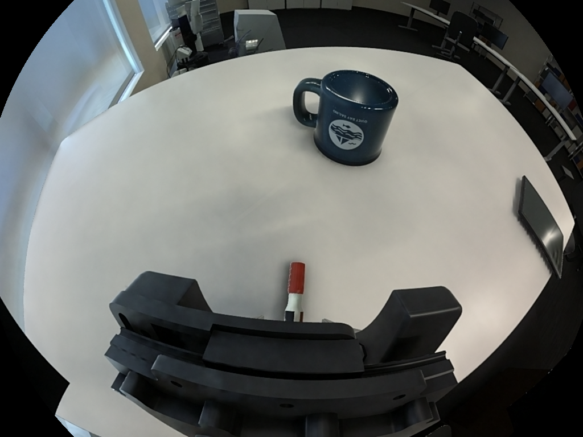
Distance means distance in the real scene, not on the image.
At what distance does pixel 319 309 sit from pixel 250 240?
0.344ft

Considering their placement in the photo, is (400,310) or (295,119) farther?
(295,119)

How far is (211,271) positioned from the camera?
217 mm

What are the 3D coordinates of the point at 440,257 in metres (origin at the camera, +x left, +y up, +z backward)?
(-0.185, -0.049, -0.217)

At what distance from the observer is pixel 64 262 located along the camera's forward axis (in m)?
0.21

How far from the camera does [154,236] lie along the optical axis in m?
0.23

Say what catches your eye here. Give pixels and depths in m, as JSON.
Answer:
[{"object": "dark blue mug", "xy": [350, 116], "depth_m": 0.202}, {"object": "marker", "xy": [293, 308], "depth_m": 0.185}, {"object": "tablet", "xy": [529, 201], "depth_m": 0.229}]

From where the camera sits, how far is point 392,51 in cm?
47.6

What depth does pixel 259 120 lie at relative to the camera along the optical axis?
0.31m

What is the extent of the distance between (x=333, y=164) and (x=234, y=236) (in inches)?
6.17

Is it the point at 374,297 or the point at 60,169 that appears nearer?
the point at 374,297

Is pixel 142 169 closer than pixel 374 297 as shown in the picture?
No

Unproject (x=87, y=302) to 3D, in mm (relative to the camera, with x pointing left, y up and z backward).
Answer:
(298, -124, -191)

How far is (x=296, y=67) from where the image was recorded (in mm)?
393

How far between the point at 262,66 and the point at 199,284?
0.47m

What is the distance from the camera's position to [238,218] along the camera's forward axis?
24.3 centimetres

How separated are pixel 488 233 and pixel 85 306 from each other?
618 millimetres

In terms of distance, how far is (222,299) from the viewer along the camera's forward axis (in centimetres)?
20.4
